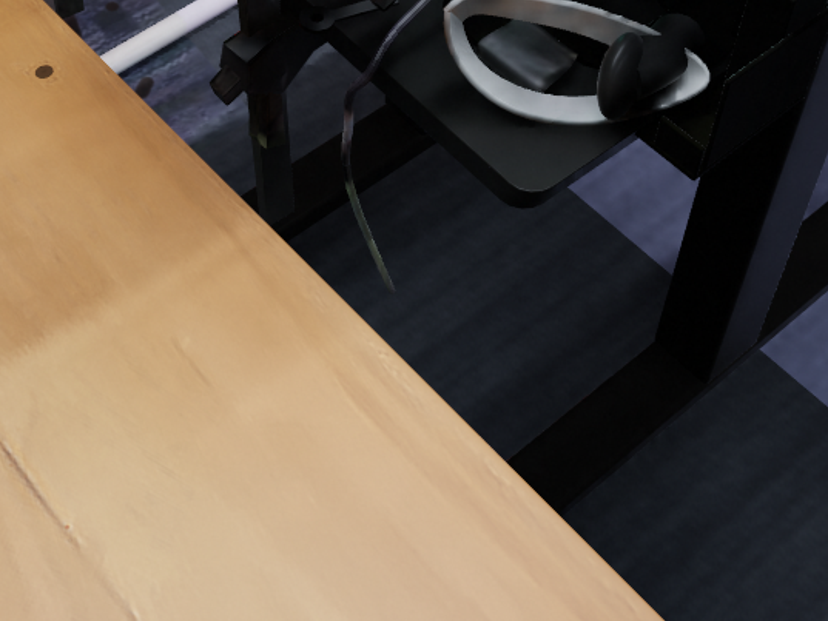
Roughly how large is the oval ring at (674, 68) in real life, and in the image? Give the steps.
Actual span ~ 12.5 cm
Edge pixels: (447, 45), (709, 82)
Span in pixels = sqrt((709 - 447)**2 + (82 - 45)**2) = 265 px
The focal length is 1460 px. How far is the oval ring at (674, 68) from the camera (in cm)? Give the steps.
Distance = focal length * actual span / span in pixels = 1460 * 12.5 / 265 = 68.9 cm
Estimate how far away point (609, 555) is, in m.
1.43
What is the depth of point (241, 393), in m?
0.58
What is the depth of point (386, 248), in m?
1.68
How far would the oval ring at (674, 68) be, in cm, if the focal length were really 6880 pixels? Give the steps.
Distance = focal length * actual span / span in pixels = 6880 * 12.5 / 265 = 324.5 cm
